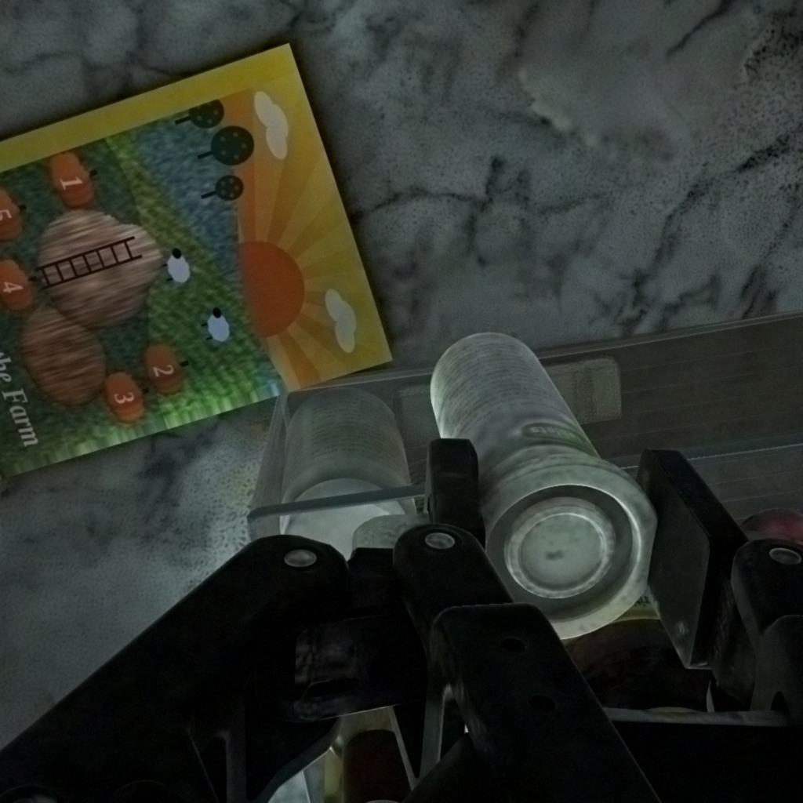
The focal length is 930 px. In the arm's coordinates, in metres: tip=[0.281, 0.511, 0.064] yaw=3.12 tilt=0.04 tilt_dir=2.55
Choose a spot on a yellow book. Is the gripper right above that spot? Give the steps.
Yellow book: pixel (132, 319)
Where the gripper would land: (492, 366)
Error right in the image: about -0.124 m
Error up in the image: about -0.041 m, ignoring height (the point only appears above the landing spot because of the viewpoint)
Image right, in the arm's axes = (cos(yaw), sin(yaw)) = (cos(3.12), sin(3.12)) = (-1.000, 0.022)
Image up, in the arm's axes = (-sin(yaw), cos(yaw)) = (-0.022, -1.000)
Move = error right * image right + error up * image up = -0.124 * (-1.000, 0.022) + (-0.041) * (-0.022, -1.000) = (0.125, 0.038) m
New position = tip + move = (0.281, 0.511) + (0.125, 0.038) = (0.406, 0.549) m
Length of the move = sqrt(0.125^2 + 0.038^2) = 0.131 m
Lined up (within 0.02 m)? 0.131 >= 0.02, so no
